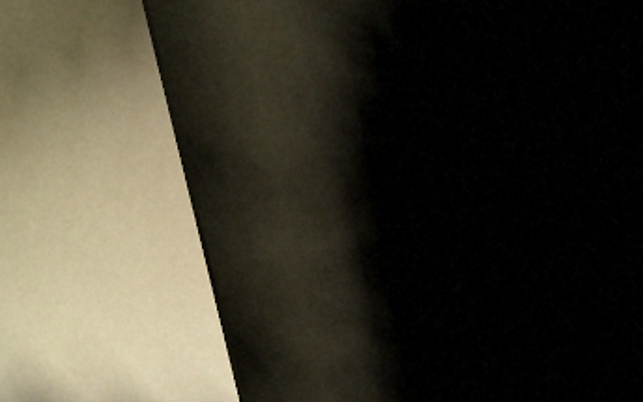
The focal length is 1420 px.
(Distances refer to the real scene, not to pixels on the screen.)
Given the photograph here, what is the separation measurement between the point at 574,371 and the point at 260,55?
1.171 metres

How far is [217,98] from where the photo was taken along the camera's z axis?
3807 mm

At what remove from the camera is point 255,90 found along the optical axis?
373.8cm

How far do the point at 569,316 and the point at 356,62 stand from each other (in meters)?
0.858

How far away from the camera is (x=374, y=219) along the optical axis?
3771 millimetres

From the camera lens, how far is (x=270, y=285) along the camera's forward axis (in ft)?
13.322

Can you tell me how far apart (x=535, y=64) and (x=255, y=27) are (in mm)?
752

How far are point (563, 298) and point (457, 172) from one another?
0.429 m

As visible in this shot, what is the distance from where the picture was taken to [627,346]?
3.605 m

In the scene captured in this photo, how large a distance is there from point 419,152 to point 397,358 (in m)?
0.685

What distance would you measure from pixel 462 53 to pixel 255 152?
0.717m

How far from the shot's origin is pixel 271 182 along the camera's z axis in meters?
3.868

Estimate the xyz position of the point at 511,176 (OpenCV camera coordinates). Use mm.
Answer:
(472, -61, 3509)

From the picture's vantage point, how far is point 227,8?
3.648 metres

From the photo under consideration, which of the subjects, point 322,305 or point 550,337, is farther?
point 322,305

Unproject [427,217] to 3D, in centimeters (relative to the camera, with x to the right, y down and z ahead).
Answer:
(27.6, 4.4, 369.0)

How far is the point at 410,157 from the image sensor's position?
3.620 m

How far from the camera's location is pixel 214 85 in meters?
3.791

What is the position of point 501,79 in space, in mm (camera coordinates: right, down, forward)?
(433, -292, 3385)
